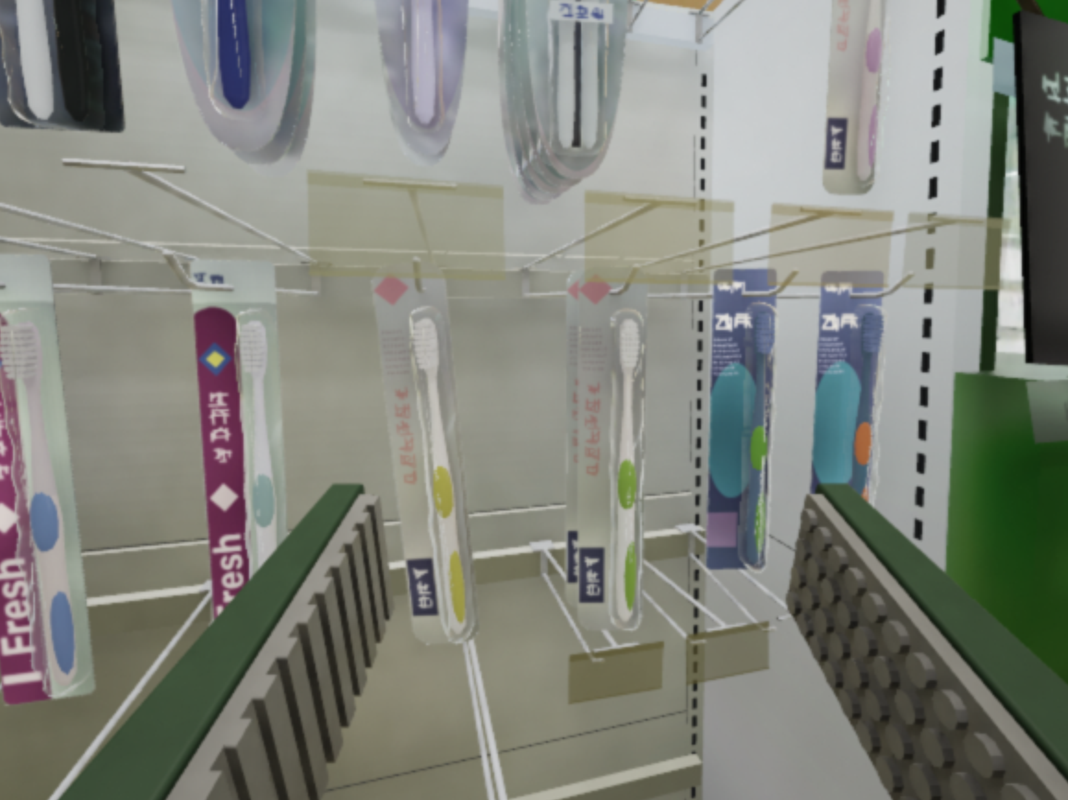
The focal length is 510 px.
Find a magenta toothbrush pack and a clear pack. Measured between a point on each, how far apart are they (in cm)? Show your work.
Magenta toothbrush pack: at (26, 631), depth ≈ 27.7 cm
Clear pack: at (427, 443), depth ≈ 28.7 cm
Difference across the image ≈ 23.6 cm
Depth difference = 28.7 - 27.7 = 1.0 cm
Total distance = √(difference across the image² + depth difference²) = √(23.6² + 1.0²) = 23.6 cm
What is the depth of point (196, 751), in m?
0.042
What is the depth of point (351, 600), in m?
0.066
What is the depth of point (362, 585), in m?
0.070
